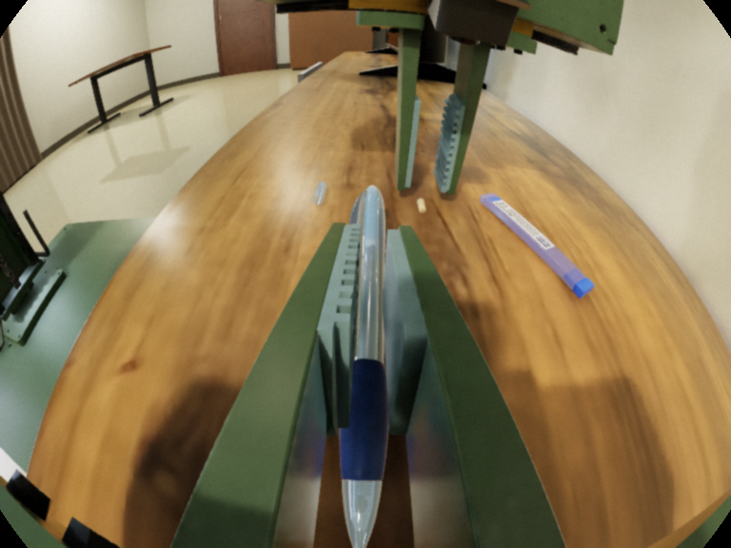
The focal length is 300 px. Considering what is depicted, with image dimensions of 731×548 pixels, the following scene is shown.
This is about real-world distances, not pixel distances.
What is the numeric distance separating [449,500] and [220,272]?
114 mm

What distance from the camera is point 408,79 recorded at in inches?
4.19

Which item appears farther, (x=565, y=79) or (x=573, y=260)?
(x=565, y=79)

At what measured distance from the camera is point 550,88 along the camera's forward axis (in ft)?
0.93

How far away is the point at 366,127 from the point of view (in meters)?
0.24

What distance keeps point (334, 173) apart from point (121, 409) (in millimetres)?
159

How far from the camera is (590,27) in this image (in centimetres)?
6.9

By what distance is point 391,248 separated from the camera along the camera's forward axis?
6.5 cm

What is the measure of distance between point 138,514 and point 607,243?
0.24 metres

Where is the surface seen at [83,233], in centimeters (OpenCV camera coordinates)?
(-63.3, -9.1, 45.7)

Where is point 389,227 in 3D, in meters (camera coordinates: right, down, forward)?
(0.011, -0.021, 0.134)

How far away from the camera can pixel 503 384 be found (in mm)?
82

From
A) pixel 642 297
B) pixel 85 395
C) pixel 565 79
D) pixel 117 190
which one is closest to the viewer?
pixel 85 395

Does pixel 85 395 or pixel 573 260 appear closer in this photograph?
pixel 85 395

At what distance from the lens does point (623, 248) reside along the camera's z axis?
0.14m

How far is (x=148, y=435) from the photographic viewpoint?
6.3 centimetres

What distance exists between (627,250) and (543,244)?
8.0 centimetres
